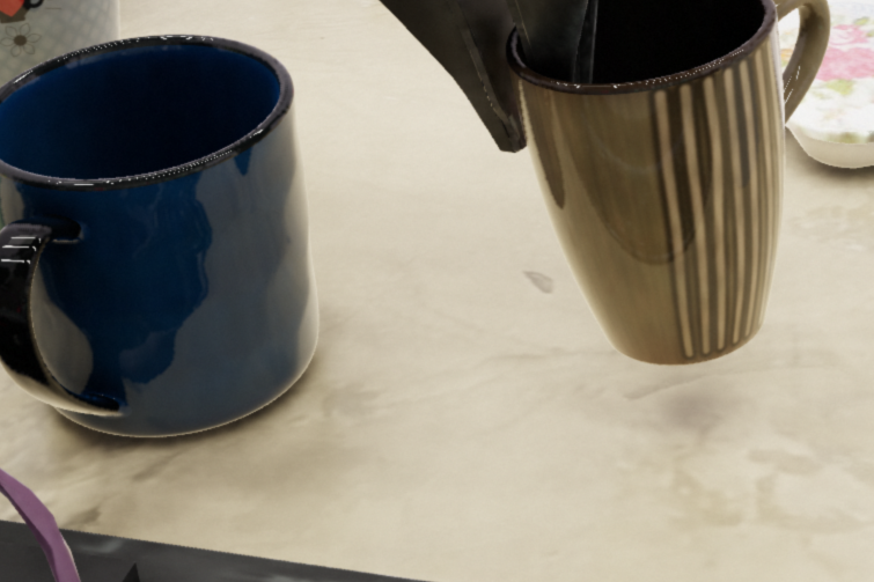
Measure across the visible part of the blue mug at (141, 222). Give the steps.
Actual size ≈ 11.8 cm
Opposite edges: (124, 39), (162, 436)
Size in pixels = √((162 - 124)² + (436 - 39)²) = 399 px
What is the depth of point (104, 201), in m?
0.567
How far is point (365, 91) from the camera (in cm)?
78.6
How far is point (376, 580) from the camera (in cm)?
53.7
